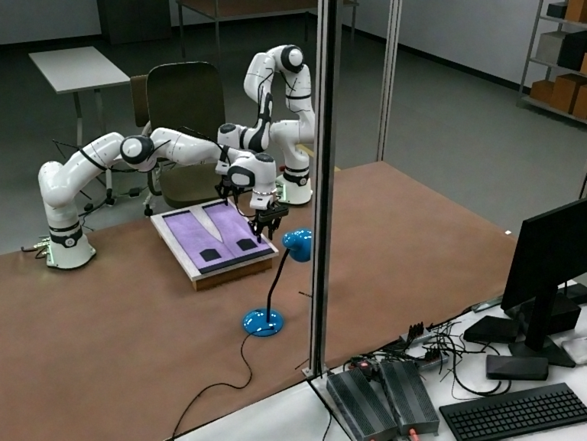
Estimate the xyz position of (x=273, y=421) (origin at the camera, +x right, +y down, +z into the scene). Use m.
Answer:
(-0.058, 0.579, 1.643)

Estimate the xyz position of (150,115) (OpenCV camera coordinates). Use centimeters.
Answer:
(-85.4, -62.1, 338.8)

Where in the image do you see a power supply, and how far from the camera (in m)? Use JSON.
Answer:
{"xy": [348, 391], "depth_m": 1.678}

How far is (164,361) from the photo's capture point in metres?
1.834

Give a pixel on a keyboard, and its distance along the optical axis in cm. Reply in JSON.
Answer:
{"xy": [552, 412], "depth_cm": 166.7}

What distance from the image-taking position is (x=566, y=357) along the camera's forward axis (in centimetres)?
186.9

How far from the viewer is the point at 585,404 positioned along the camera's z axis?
1.716 meters

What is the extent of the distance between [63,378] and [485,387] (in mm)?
1313

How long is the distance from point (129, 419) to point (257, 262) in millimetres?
794

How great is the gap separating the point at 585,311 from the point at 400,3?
1627mm

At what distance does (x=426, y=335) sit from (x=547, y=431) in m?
0.462

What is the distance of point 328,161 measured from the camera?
4.720 ft

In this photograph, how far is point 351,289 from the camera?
2173 mm

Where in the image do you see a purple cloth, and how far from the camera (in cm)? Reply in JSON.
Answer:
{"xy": [186, 225], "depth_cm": 237.2}

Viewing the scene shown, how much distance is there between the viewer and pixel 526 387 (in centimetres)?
176.9

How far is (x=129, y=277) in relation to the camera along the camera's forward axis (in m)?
2.214

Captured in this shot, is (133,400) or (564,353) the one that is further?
(564,353)

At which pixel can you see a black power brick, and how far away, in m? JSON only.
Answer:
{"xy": [527, 369], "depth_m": 1.794}

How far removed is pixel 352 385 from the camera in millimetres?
1698

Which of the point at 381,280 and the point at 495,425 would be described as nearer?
the point at 495,425

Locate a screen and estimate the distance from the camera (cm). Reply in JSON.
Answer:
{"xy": [543, 262], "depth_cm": 169.4}

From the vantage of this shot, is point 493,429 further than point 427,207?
No
